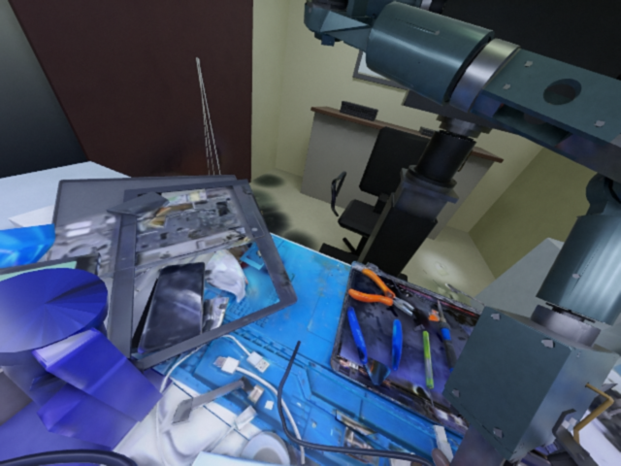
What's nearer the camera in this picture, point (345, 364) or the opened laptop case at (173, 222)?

Point (345, 364), I think.

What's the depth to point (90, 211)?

I'd say 14.5 inches.

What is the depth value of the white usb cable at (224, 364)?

Looks like 9.9 inches.

